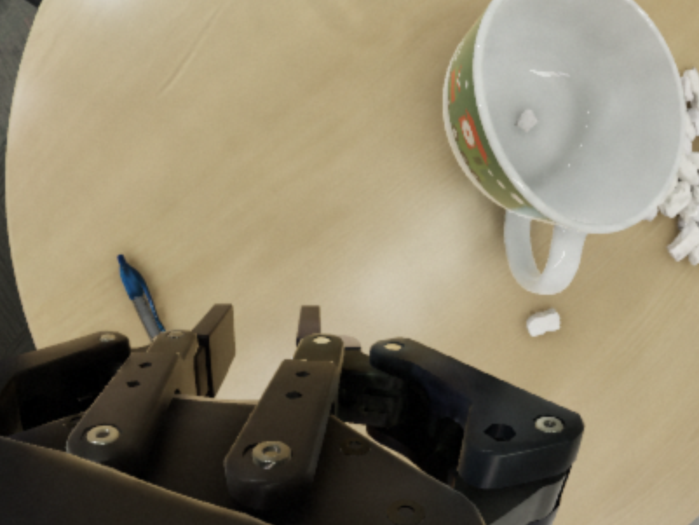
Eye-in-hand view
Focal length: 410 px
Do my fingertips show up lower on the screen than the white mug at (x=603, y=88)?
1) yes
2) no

1) yes

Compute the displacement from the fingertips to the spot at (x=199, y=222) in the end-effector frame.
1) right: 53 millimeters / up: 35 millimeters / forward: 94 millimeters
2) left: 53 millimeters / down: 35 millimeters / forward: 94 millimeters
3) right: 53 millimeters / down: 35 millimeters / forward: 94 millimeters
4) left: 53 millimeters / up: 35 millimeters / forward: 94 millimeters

4) left: 53 millimeters / up: 35 millimeters / forward: 94 millimeters

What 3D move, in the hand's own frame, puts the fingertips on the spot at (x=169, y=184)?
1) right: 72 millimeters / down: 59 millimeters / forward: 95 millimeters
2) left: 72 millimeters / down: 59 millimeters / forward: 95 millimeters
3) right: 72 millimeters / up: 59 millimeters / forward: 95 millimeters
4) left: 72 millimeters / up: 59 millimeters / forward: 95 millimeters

4) left: 72 millimeters / up: 59 millimeters / forward: 95 millimeters

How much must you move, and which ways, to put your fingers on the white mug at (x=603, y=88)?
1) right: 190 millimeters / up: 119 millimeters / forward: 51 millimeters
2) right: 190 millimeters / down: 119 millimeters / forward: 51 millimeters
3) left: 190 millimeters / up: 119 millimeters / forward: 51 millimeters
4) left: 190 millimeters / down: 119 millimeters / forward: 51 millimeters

1) right: 190 millimeters / up: 119 millimeters / forward: 51 millimeters

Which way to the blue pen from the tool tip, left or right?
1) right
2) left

2) left

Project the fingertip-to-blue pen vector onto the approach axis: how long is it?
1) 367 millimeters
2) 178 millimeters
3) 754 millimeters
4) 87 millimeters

4) 87 millimeters

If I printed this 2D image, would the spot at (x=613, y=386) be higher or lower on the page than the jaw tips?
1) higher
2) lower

2) lower

